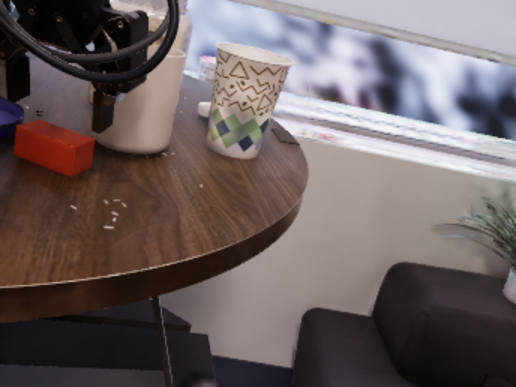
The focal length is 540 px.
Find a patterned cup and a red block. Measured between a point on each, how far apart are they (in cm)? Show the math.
Patterned cup: at (254, 75), depth ≈ 55.6 cm
Red block: at (48, 141), depth ≈ 45.1 cm
Difference across the image ≈ 18.7 cm
Depth difference = 55.6 - 45.1 = 10.5 cm
Total distance = √(difference across the image² + depth difference²) = √(18.7² + 10.5²) = 21.4 cm
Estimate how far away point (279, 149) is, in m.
0.66
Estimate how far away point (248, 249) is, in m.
0.43
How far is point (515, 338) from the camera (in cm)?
129.3
